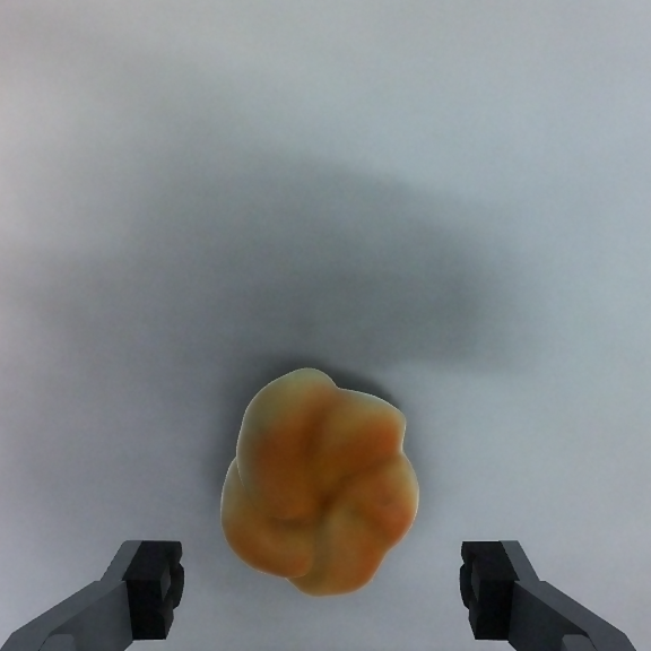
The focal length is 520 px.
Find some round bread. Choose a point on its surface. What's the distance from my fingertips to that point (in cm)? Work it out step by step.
Where the fingertips would meet: at (321, 557), depth ≈ 14.5 cm
Round bread: at (298, 457), depth ≈ 21.1 cm
Forward = object depth − fingertip depth = 21.1 − 14.5 = 6.6 cm
Right of the fingertips ≈ -1.1 cm
Down from the fingertips ≈ -1.2 cm
Total distance = √(forward² + right² + down²) = √(6.6² + (-1.1)² + (-1.2)²) = 6.8 cm
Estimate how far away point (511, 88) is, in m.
0.20
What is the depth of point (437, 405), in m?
0.24
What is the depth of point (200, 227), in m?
0.22
